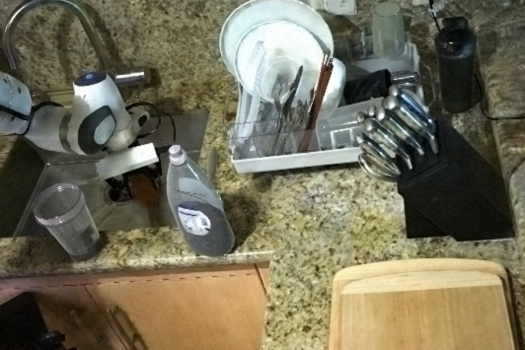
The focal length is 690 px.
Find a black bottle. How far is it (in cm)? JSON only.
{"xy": [449, 77], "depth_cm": 150.2}
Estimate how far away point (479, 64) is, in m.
1.686
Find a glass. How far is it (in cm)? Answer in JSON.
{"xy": [383, 18], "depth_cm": 156.5}
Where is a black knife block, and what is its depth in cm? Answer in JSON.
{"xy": [452, 179], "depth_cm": 119.8}
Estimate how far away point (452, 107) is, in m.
1.565
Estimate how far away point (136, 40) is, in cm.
177.0
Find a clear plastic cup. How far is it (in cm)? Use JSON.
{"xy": [54, 208], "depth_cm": 141.3}
